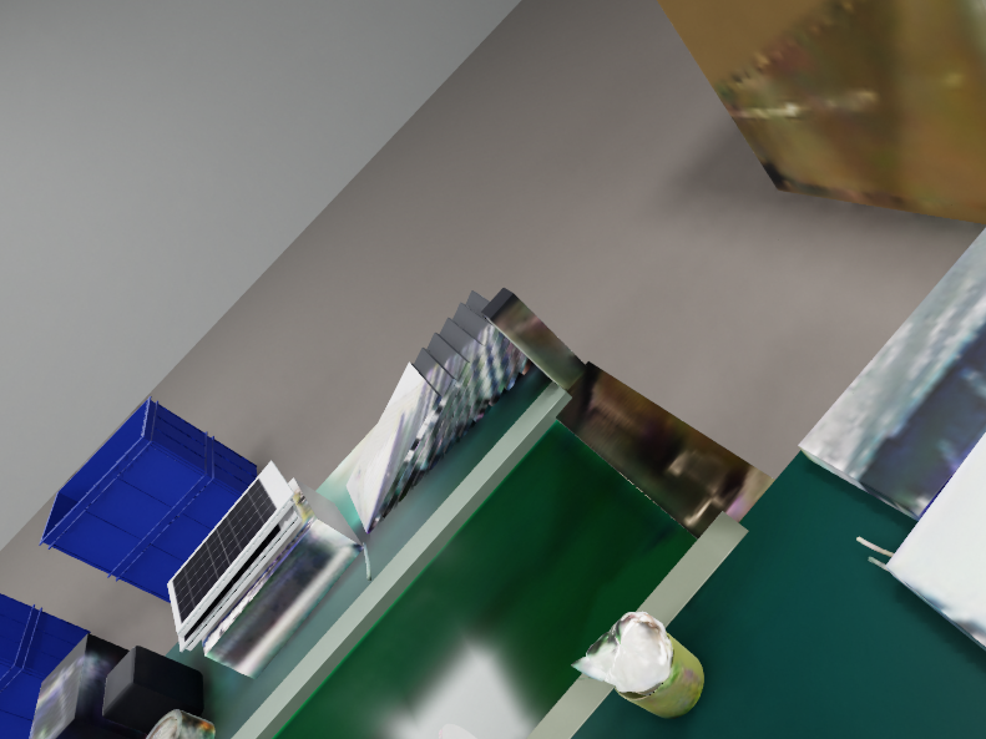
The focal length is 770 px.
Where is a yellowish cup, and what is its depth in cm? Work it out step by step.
Location: (684, 683)
Edges: (642, 707), (693, 655)
Size in the image = sqrt((693 - 642)^2 + (707 - 655)^2) = 73 px
Real size: about 6.6 cm
Depth = focal length * real size / size in the image = 770 * 6.6 / 73 = 69.6 cm
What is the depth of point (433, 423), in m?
1.24
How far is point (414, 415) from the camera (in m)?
1.27
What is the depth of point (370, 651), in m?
1.09
